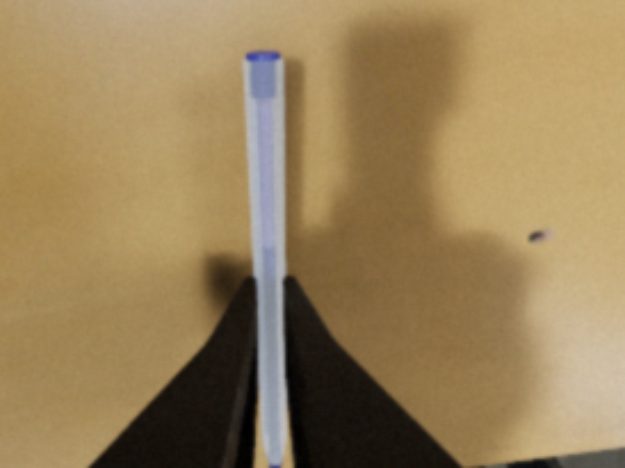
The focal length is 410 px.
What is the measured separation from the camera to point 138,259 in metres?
0.13

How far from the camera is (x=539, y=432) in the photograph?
0.652ft

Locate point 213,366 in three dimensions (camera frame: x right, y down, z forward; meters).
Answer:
(-0.017, 0.021, 0.069)

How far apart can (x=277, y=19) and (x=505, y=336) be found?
0.14 m

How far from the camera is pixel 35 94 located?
0.10 meters

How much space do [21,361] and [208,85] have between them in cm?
13.4

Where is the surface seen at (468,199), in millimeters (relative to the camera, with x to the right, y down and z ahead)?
(46, -12, 130)

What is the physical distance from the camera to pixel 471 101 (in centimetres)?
11.3

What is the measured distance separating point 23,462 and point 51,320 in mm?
95

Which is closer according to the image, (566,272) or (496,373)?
(566,272)

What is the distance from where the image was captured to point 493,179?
0.417 feet

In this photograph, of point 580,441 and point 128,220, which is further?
point 580,441

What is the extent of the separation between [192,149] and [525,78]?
0.09 m

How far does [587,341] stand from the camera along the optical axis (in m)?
0.17

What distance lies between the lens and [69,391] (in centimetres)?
16.6

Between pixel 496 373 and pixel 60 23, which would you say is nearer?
pixel 60 23

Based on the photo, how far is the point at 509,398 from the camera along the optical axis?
0.18m
